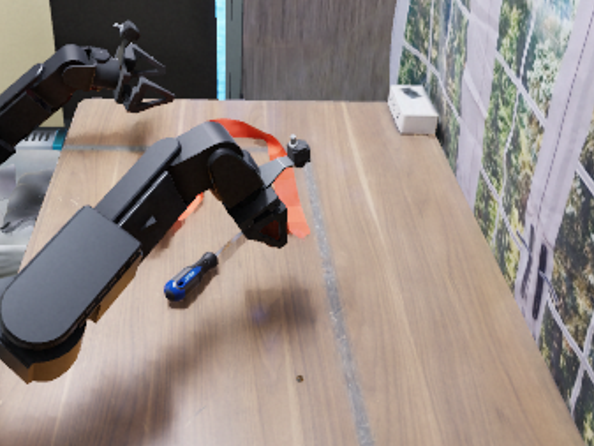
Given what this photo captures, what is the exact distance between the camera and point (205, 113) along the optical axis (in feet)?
5.322

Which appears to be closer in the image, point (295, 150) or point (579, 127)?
point (579, 127)

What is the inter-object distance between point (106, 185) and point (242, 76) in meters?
1.715

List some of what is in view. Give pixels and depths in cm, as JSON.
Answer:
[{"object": "screwdriver", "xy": [182, 289], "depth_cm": 110.5}, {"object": "white box", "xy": [416, 106], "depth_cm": 159.1}]

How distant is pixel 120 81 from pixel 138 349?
0.552 metres

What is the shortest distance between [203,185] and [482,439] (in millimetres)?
455

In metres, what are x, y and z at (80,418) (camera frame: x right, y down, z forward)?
(-0.261, 0.235, 0.939)

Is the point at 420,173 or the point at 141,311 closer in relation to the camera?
the point at 141,311

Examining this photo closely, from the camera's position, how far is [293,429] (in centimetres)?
94.6

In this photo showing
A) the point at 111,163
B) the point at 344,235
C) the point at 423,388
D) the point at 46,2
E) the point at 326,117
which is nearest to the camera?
the point at 423,388

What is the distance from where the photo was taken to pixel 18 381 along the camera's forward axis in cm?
98.2

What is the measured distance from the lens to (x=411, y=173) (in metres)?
1.461

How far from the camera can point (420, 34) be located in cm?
168.7

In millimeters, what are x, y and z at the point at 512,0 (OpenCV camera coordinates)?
(308, -319, 1129)

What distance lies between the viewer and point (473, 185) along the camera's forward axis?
1.381m

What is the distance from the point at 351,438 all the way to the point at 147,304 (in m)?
0.358

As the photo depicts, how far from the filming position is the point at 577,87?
92.8 cm

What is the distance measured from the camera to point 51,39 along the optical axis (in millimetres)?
2655
